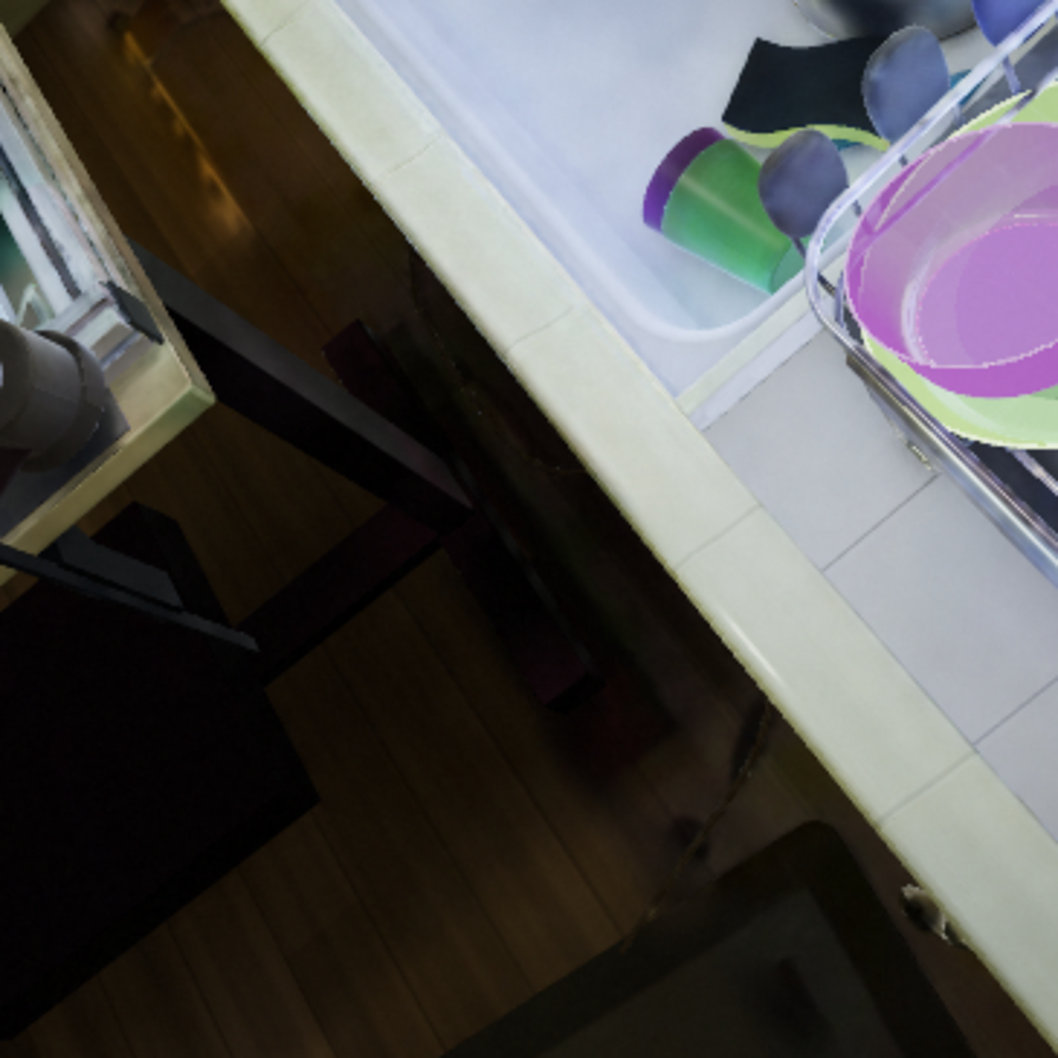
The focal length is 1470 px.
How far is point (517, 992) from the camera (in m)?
1.68
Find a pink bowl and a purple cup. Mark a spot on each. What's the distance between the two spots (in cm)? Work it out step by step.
Pink bowl: at (986, 317), depth ≈ 63.9 cm
Purple cup: at (702, 140), depth ≈ 93.6 cm
Difference across the image ≈ 17.4 cm
Depth difference = 93.6 - 63.9 = 29.7 cm
Total distance = √(difference across the image² + depth difference²) = √(17.4² + 29.7²) = 34.4 cm
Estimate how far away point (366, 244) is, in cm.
207.5
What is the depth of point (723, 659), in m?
1.69
